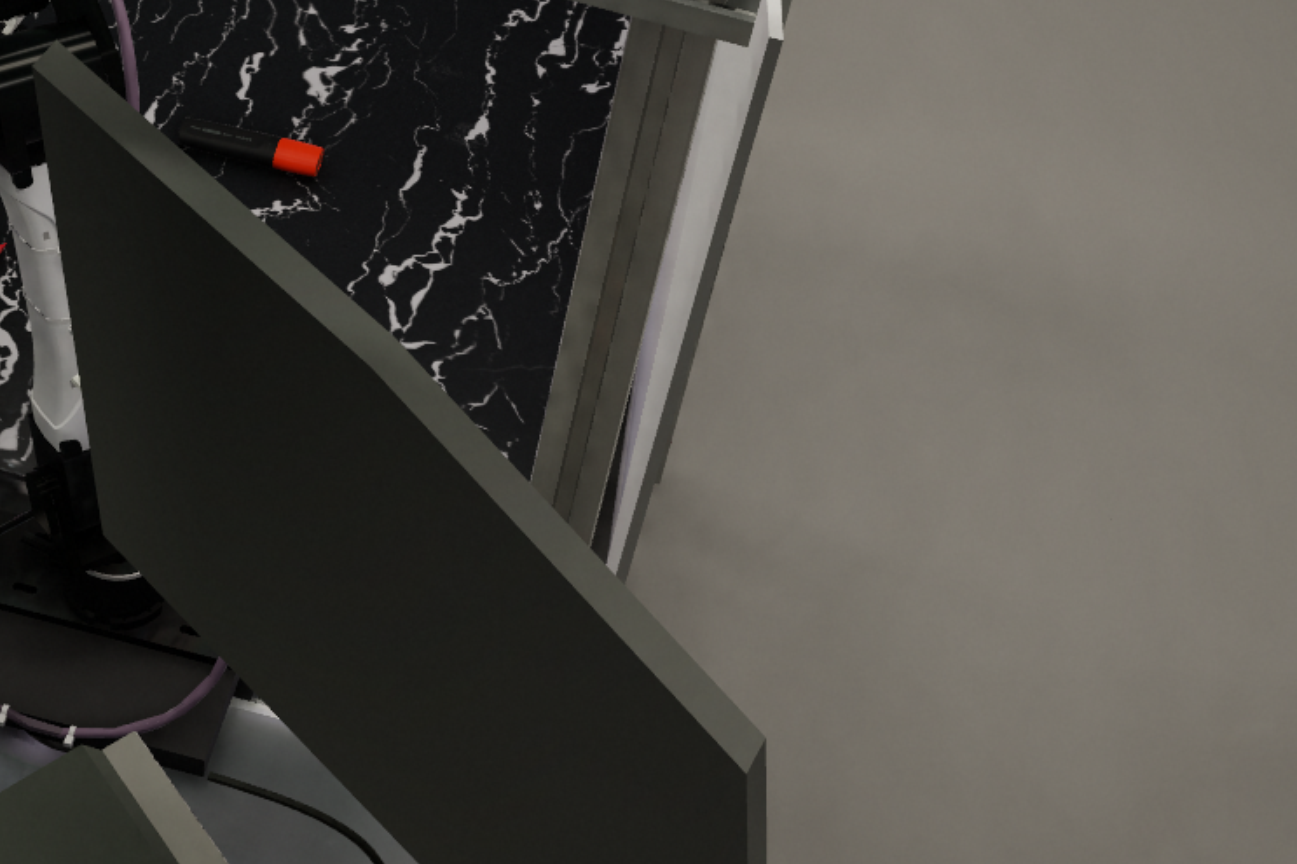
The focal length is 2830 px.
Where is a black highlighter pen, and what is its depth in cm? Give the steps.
Location: (264, 147)
Edge pixels: (179, 129), (275, 152)
Size in the image = √((275 - 179)² + (152 - 129)²) = 99 px
Real size ≈ 7.3 cm
Depth = focal length · real size / size in the image = 2830 · 7.3 / 99 = 208.7 cm
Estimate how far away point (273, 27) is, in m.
2.192
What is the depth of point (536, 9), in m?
2.248
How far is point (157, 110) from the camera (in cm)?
211.8
